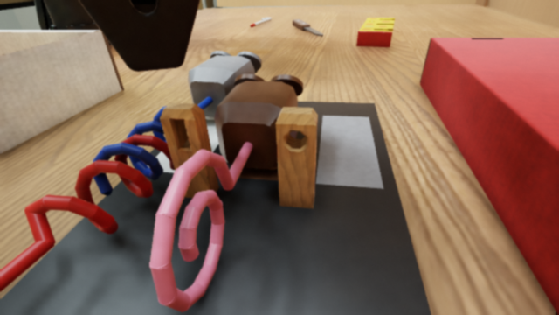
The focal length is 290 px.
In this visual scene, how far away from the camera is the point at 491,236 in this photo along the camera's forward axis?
0.404ft

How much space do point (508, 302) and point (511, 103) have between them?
0.287ft

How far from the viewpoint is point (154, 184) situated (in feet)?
0.507

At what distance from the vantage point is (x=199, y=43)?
490mm

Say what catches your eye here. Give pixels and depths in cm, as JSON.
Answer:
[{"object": "cheese", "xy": [376, 37], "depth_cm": 40.9}, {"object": "knife", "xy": [305, 26], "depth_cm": 53.9}, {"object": "brown mouse", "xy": [248, 121], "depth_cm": 13.8}]

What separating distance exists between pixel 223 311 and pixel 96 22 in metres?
0.092

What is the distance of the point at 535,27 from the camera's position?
0.491 meters

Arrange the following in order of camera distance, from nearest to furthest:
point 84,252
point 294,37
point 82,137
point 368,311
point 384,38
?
point 368,311, point 84,252, point 82,137, point 384,38, point 294,37

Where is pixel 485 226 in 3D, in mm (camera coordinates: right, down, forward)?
(92, 31, 128)

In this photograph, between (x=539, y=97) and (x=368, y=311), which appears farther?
(x=539, y=97)

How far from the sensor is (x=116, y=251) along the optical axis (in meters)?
0.118

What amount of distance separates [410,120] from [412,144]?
38 mm

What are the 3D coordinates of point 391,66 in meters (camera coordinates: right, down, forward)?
(0.131, -0.106, 0.334)

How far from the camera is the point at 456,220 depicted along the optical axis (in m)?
0.132

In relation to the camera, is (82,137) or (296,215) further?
(82,137)

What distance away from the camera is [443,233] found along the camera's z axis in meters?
0.126

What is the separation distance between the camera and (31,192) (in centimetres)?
16.1

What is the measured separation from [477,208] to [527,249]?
0.094 feet
